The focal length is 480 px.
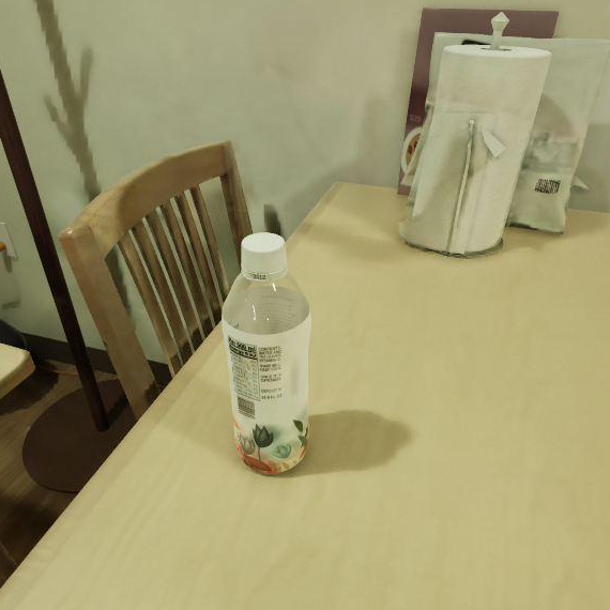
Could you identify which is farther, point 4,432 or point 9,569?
point 4,432

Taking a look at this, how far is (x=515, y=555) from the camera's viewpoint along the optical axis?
1.164ft

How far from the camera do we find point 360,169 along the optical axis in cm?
102.9

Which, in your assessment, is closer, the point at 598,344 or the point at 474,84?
the point at 598,344

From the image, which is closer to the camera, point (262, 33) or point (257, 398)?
point (257, 398)

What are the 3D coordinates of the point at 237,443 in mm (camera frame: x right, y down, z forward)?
(-58, 119, 412)

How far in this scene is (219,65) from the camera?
1002 millimetres

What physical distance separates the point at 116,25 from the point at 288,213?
0.538 m

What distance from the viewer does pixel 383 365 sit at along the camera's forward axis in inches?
21.07

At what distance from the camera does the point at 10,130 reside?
980 mm

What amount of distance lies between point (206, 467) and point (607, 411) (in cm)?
39.9

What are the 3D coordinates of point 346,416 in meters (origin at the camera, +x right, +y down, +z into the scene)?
(0.041, 0.110, 0.471)

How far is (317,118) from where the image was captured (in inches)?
39.33

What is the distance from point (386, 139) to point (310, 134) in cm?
16.4

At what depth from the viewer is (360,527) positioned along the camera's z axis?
1.227 feet

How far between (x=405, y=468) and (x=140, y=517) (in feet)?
0.733

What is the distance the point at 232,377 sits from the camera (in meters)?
0.366
